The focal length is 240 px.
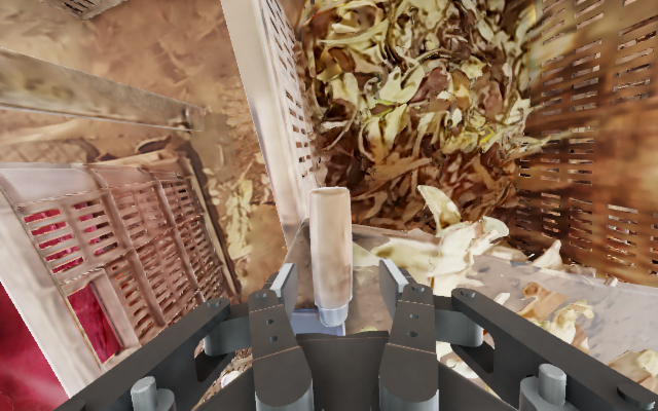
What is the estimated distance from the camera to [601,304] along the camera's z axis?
0.172 m

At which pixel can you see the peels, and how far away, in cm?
(442,259), 16.3 cm

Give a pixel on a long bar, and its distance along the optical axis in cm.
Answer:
(69, 97), 20.7 cm

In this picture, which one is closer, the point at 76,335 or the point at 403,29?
the point at 76,335

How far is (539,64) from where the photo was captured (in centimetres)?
31.2

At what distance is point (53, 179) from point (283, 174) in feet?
0.787

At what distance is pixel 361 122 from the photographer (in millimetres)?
308

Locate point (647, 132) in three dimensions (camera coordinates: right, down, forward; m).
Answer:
(0.296, -0.068, 0.223)

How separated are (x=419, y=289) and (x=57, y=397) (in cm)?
48.6

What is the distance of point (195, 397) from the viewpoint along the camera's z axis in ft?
0.266

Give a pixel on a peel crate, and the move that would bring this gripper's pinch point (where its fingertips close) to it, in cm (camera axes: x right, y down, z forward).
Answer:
(625, 169), offset (29.6, -8.2, 9.7)

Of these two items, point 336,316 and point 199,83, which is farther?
point 199,83

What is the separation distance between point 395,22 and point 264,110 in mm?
226

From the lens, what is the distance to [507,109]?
1.098ft

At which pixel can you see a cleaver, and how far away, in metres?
(330, 229), 0.145 metres

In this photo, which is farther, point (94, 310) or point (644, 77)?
point (94, 310)

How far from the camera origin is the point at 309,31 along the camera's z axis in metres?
0.295

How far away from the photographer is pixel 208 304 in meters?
0.098

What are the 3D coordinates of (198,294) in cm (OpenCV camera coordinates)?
(-21.5, 14.7, 39.6)

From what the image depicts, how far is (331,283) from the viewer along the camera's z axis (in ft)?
0.498

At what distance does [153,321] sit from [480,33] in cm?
56.6
